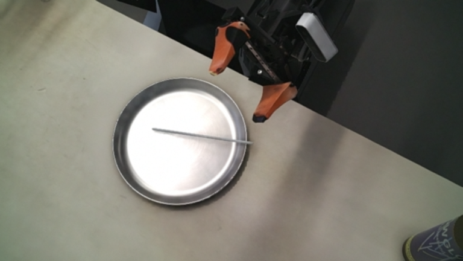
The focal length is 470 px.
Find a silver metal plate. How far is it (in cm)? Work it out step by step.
Pixel: (173, 168)
Edge pixels: (179, 77), (179, 205)
Span in the image = 205 − 77 = 128 px
Physical span ≈ 25.9 cm
Depth = focal length × physical span / span in the image = 470 × 25.9 / 128 = 95.1 cm
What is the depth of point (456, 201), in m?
0.875
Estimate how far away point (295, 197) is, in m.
0.885
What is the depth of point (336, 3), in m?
1.597
